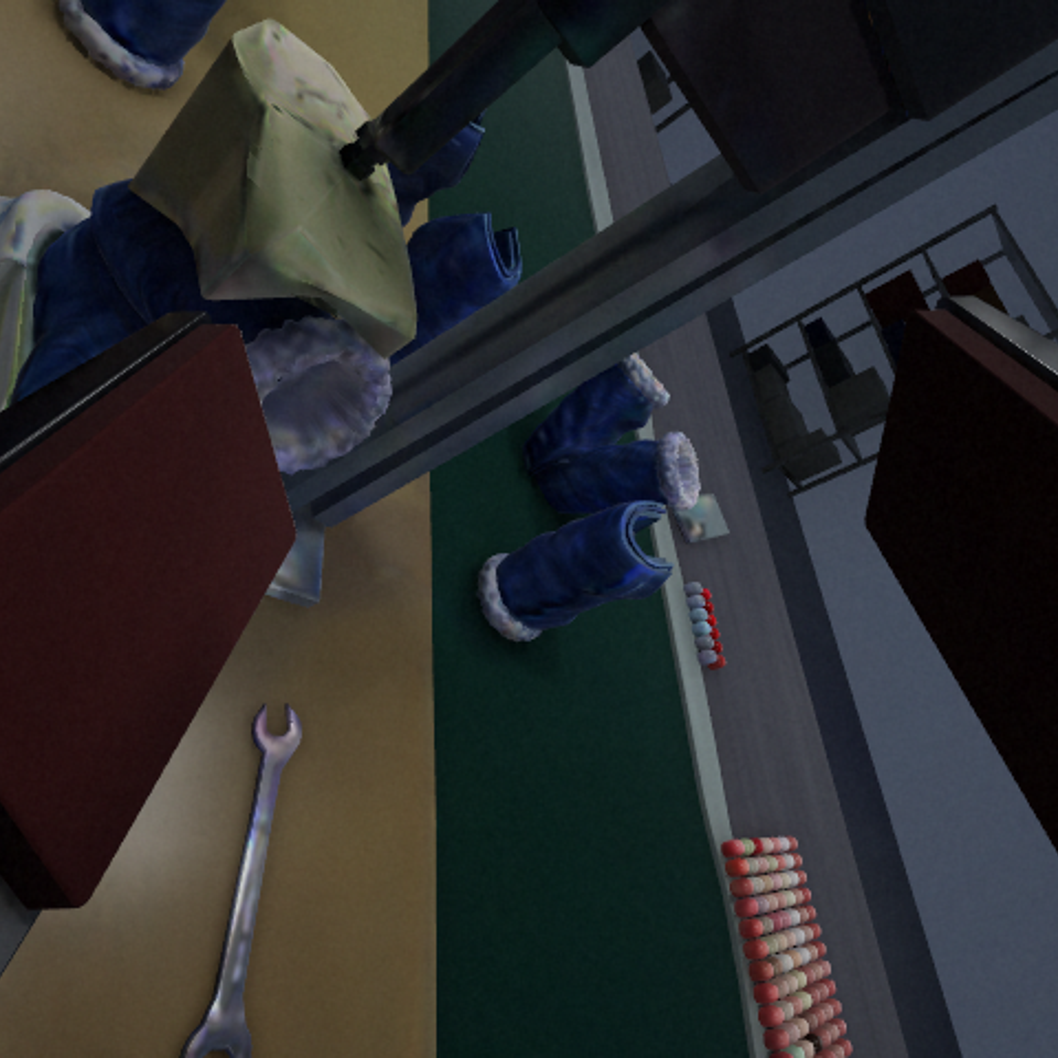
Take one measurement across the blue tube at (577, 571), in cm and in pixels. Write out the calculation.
Actual span ≈ 6.6 cm
Endpoints: (561, 527), (591, 608)
Span in the image = √((591 - 561)² + (608 - 527)²) = 86 px
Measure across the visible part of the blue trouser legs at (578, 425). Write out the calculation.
Actual span ≈ 14.4 cm
Endpoints: (524, 459), (654, 379)
Span in the image = √((654 - 524)² + (459 - 379)²) = 153 px
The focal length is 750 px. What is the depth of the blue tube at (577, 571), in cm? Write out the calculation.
Depth = focal length × actual span / span in the image = 750 × 6.6 / 86 = 57.6 cm
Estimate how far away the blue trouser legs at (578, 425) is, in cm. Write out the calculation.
Depth = focal length × actual span / span in the image = 750 × 14.4 / 153 = 70.6 cm
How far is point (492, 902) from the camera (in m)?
0.48
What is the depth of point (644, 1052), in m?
0.54
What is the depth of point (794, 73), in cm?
26.6
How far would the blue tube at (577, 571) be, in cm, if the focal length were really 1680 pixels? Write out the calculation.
Depth = focal length × actual span / span in the image = 1680 × 6.6 / 86 = 128.9 cm
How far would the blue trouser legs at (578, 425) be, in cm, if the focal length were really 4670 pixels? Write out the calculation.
Depth = focal length × actual span / span in the image = 4670 × 14.4 / 153 = 439.5 cm
